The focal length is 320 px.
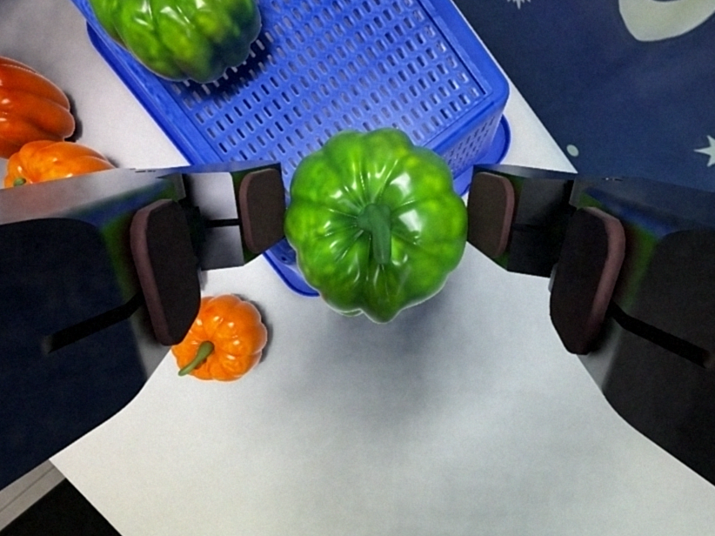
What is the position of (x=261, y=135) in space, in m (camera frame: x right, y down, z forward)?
(-0.062, -0.087, 0.207)

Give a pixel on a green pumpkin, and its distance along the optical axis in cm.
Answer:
(405, 235), 12.0 cm

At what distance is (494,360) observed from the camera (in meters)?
0.327

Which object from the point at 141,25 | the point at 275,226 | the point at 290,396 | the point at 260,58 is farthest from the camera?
the point at 290,396

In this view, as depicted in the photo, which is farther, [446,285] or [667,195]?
[446,285]

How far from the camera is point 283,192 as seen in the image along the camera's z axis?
0.445 ft

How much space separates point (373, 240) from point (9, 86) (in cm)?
35.5

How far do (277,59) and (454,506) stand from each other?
446 mm

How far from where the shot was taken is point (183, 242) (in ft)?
0.246

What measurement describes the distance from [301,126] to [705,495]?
0.553 meters

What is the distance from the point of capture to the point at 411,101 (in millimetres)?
200

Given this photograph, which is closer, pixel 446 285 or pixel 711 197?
pixel 711 197

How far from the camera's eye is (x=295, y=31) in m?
0.199

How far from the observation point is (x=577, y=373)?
1.070ft

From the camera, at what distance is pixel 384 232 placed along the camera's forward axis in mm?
102

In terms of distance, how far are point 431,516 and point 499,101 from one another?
40.6 cm

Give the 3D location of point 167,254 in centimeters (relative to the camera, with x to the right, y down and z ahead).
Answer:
(-3.9, -0.3, 6.7)

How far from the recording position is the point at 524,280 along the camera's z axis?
0.318 m
